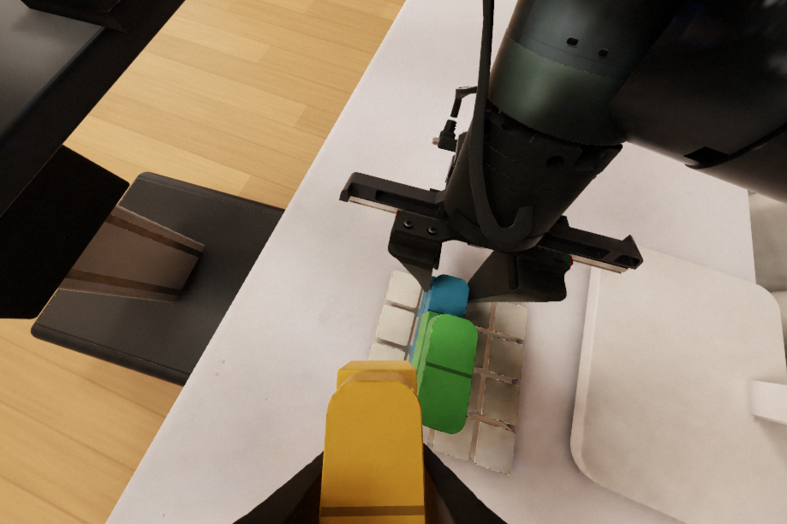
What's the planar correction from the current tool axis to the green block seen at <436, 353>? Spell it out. right thirty-one millimetres / up ten millimetres
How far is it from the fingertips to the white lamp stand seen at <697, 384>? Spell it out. two hundred ninety-five millimetres
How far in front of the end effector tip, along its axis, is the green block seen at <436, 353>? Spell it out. fifty-three millimetres
